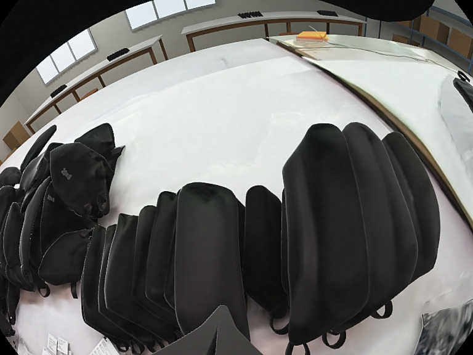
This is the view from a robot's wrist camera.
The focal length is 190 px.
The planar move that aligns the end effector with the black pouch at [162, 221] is 82 millimeters to the left and 25 millimeters up.
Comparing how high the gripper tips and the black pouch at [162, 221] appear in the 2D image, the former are lower.
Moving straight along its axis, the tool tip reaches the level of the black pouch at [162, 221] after 123 millimeters.
